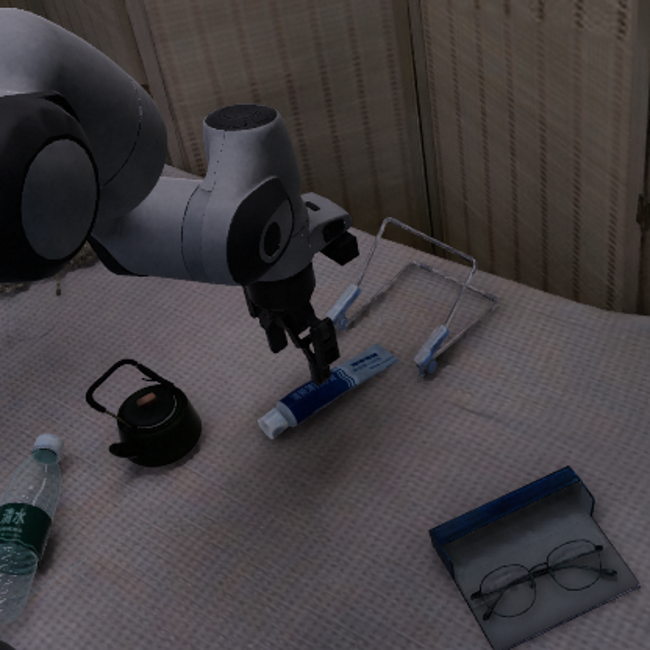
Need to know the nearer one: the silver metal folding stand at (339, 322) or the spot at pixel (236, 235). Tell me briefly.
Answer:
The nearer one is the spot at pixel (236, 235).
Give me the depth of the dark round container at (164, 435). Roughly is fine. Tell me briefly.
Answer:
Looks like 121 centimeters.
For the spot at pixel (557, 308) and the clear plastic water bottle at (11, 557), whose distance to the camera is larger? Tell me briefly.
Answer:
I'd go with the spot at pixel (557, 308).
